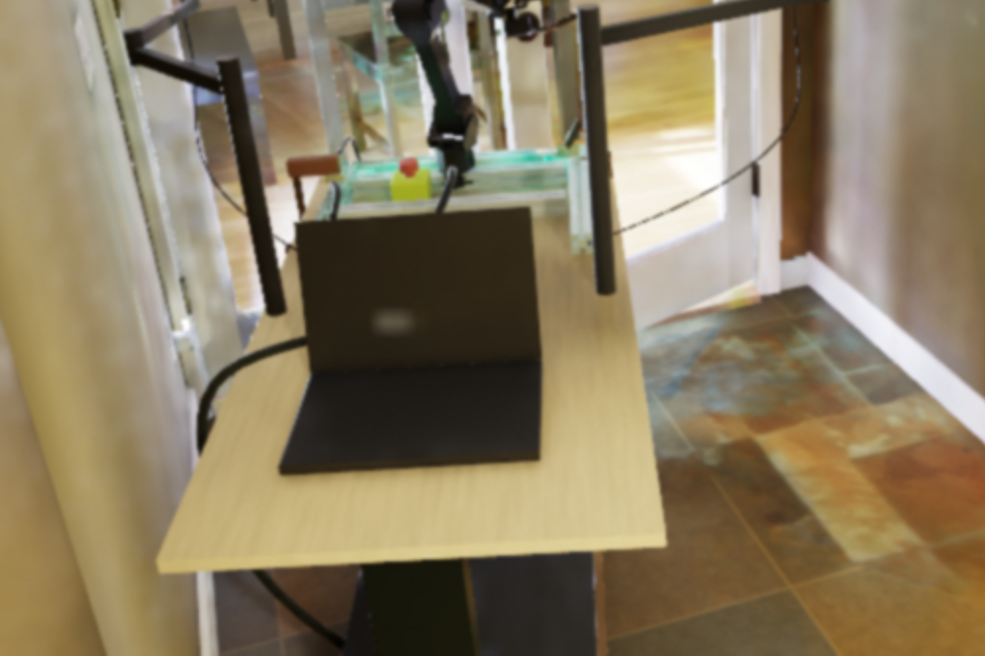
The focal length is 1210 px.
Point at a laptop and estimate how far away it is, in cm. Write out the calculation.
Location: (424, 286)
Edges: (307, 346), (539, 333)
Apparent size = √((539 - 307)² + (346 - 333)²) = 232 px
Actual size ≈ 33.8 cm
Distance = focal length · actual size / apparent size = 1210 · 33.8 / 232 = 176.3 cm
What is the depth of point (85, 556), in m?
1.32
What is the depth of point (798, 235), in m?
3.38
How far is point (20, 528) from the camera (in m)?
1.05
